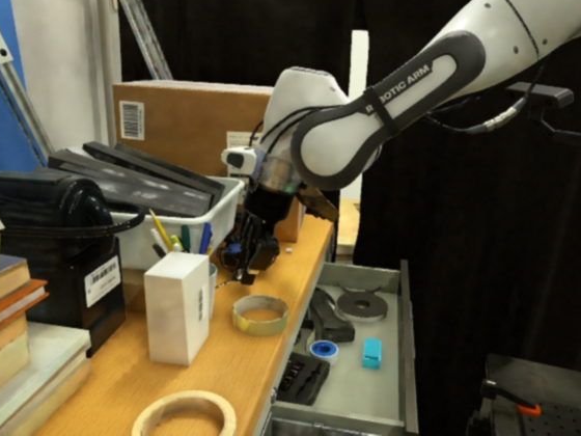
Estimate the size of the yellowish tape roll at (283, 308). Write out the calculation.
Actual size ≈ 7.9 cm
Edges: (233, 316), (288, 316)
Size in the image = 288 − 233 = 55 px
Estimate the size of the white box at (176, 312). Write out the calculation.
Actual size ≈ 14.3 cm
Edges: (176, 252), (176, 364)
Size in the image = 364 − 252 = 112 px
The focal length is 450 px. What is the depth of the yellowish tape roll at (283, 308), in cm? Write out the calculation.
Depth = focal length × actual size / size in the image = 450 × 7.9 / 55 = 64.6 cm
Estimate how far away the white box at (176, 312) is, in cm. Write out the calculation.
Depth = focal length × actual size / size in the image = 450 × 14.3 / 112 = 57.5 cm
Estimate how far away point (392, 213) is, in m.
1.401
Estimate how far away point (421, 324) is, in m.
1.540
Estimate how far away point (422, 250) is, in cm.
141.4
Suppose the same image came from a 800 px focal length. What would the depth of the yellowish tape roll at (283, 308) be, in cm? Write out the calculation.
Depth = focal length × actual size / size in the image = 800 × 7.9 / 55 = 114.9 cm
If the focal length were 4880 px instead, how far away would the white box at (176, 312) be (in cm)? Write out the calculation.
Depth = focal length × actual size / size in the image = 4880 × 14.3 / 112 = 623.1 cm
